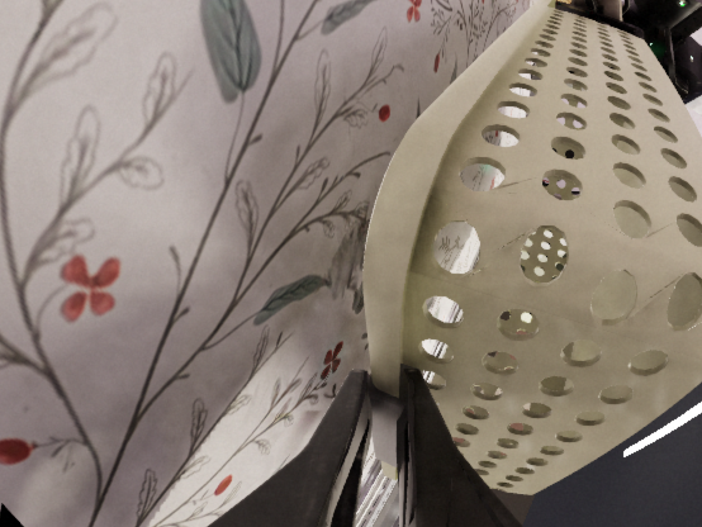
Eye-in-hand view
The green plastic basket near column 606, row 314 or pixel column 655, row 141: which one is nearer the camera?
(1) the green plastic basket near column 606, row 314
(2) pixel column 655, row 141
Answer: (2)
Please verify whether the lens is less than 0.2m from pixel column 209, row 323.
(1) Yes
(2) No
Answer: (1)
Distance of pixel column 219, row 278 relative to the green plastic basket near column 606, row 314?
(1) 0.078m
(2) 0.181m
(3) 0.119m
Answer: (2)
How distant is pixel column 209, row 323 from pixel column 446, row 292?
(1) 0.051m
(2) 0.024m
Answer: (1)
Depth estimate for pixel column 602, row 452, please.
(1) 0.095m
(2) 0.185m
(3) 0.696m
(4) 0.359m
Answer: (1)
